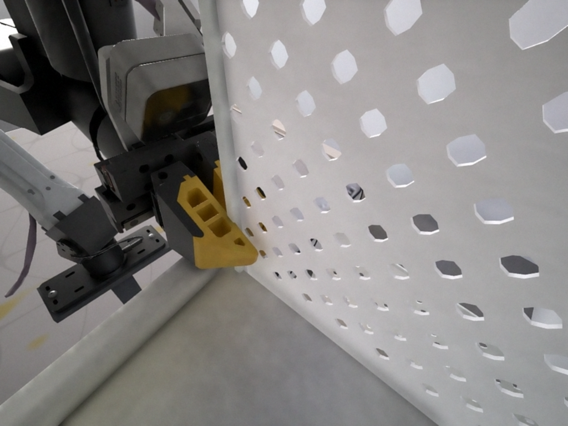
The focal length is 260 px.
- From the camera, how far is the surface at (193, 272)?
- ~177 mm.
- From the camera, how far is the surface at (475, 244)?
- ~77 mm.
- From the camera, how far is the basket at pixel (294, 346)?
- ~160 mm.
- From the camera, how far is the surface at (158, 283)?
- ~169 mm.
